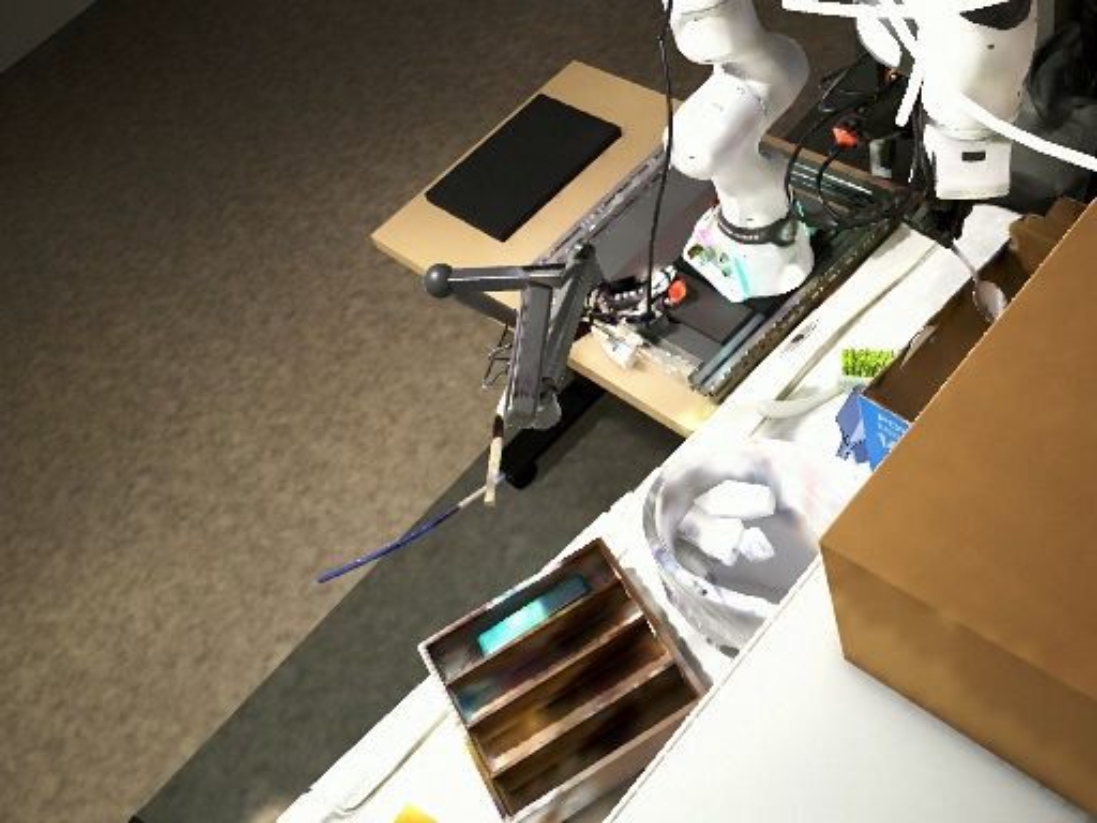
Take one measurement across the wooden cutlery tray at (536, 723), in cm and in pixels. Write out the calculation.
Physical size ≈ 27.5 cm
Edge pixels: (467, 746), (663, 628)
Size in the image = √((663 − 467)² + (746 − 628)²) = 229 px
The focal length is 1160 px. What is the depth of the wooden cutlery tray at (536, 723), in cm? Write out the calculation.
Depth = focal length × physical size ÷ size in the image = 1160 × 27.5 ÷ 229 = 139.3 cm
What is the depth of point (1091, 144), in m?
2.855
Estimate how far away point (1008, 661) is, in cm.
51.6
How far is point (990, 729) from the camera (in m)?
0.590
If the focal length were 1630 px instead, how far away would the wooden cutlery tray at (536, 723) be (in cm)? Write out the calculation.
Depth = focal length × physical size ÷ size in the image = 1630 × 27.5 ÷ 229 = 195.7 cm
